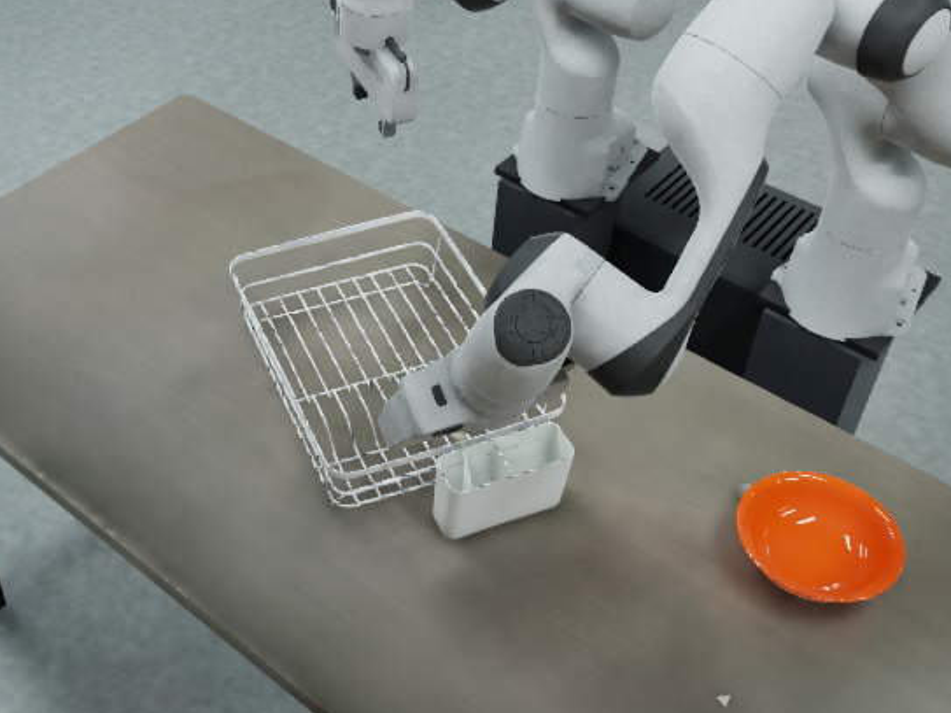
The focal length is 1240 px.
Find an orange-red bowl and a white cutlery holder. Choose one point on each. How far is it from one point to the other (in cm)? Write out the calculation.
Orange-red bowl: at (832, 550), depth ~ 137.0 cm
White cutlery holder: at (500, 489), depth ~ 135.4 cm
Offset in the image plane ~ 37.7 cm
Depth offset = 137.0 - 135.4 = 1.6 cm
Distance = sqrt(offset in the image plane**2 + depth offset**2) = sqrt(37.7**2 + 1.6**2) = 37.7 cm
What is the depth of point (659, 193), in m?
2.029
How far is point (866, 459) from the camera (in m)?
1.483
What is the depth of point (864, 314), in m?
1.607
